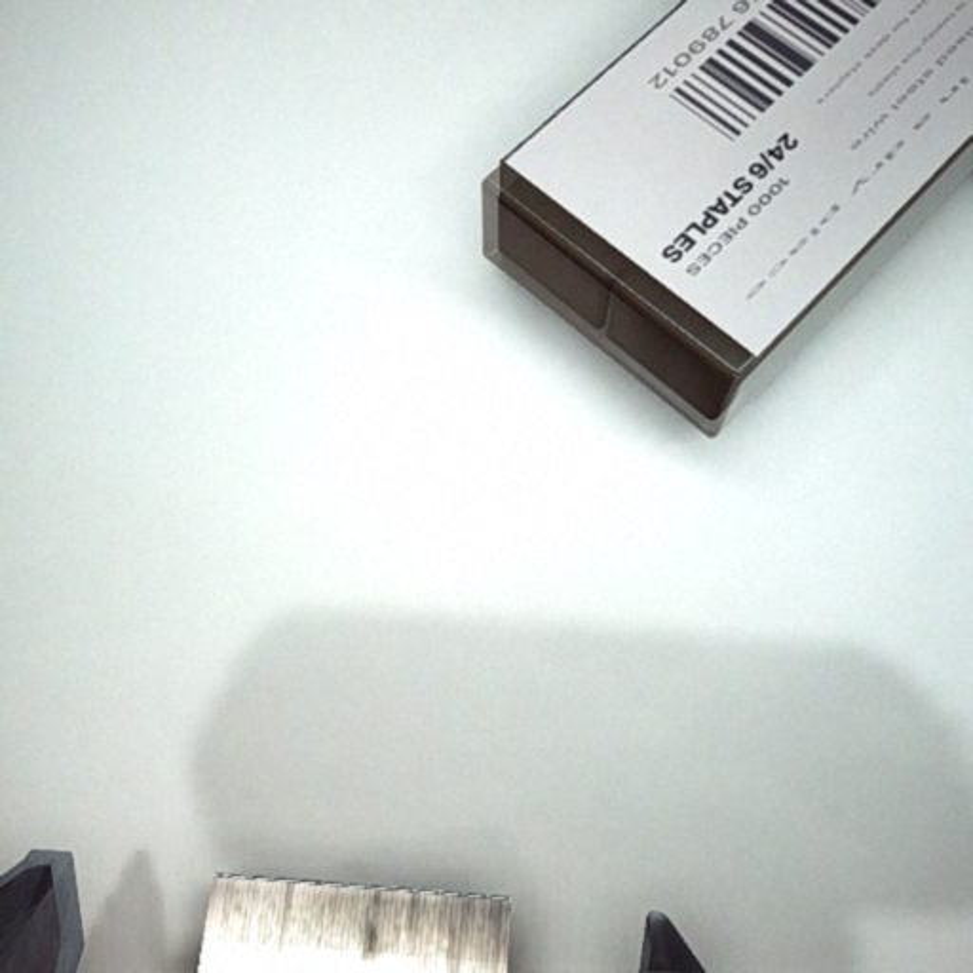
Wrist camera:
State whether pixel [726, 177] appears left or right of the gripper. right
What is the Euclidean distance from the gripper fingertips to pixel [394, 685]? 3.2 cm
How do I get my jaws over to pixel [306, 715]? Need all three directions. left 0.8 cm, up 0.4 cm and forward 2.8 cm
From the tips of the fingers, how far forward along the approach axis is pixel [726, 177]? 6.2 cm
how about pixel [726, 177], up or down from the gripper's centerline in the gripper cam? up
